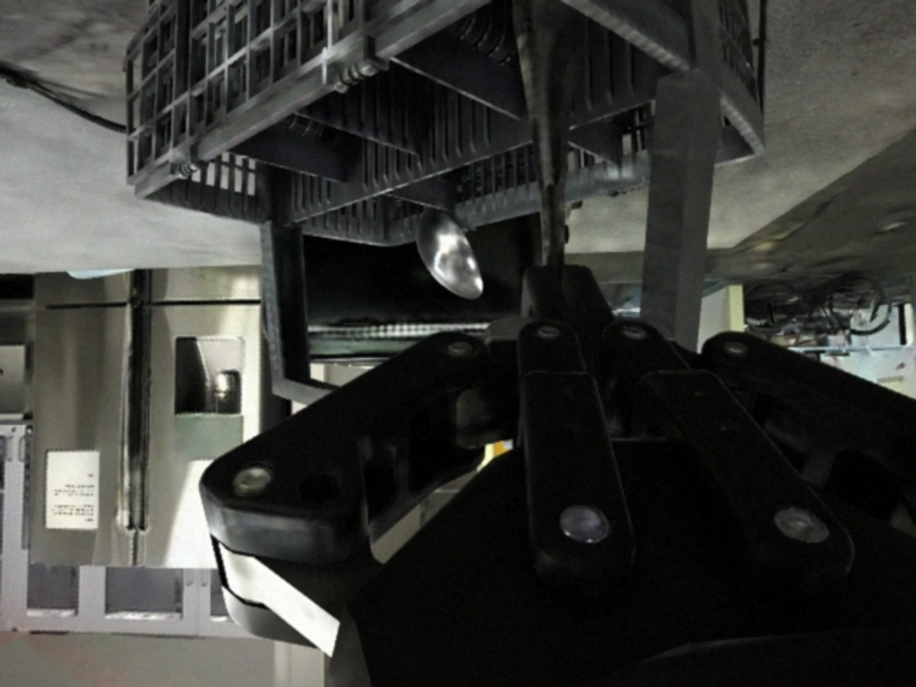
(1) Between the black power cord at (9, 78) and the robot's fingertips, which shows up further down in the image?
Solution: The robot's fingertips.
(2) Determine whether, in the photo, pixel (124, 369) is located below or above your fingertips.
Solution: Below.
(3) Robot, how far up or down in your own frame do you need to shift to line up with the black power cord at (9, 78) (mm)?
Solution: up 29
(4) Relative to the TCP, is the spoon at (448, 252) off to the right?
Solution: Nope.
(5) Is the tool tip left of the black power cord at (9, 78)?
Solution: Nope.
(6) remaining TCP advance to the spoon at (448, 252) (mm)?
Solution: 163
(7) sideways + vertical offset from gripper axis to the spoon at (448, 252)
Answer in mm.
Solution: left 29, then down 47
